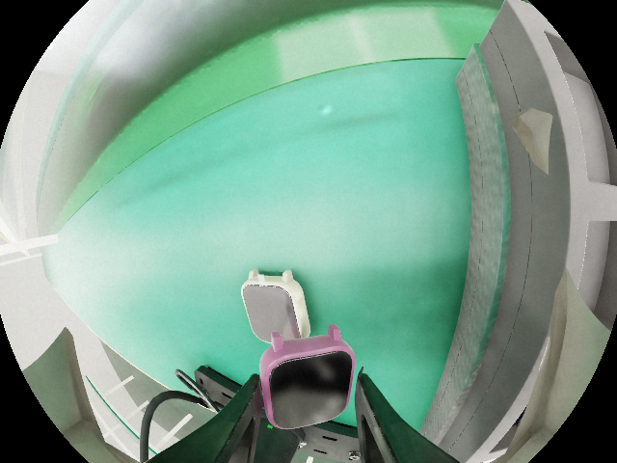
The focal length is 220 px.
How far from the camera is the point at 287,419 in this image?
0.239ft

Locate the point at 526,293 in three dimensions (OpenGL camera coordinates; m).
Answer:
(0.083, -0.024, -0.051)

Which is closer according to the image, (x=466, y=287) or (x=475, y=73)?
(x=475, y=73)

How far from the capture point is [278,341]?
0.252 ft

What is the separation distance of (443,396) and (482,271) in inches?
3.81

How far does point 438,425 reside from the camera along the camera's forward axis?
0.305 feet

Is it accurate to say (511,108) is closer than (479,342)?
Yes

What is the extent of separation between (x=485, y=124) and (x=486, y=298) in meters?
0.084

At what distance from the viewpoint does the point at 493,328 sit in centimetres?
7.3

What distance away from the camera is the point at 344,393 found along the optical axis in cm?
8.1

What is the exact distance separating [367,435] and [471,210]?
12.6 centimetres

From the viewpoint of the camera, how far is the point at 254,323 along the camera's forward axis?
13.8cm

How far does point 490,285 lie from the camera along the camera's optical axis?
77 mm

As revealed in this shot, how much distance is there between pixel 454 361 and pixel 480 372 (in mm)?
30

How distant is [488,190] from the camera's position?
0.080 m

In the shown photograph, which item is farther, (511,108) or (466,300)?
(466,300)

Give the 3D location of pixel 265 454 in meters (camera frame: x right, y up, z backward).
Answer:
(-0.035, -0.180, -0.109)
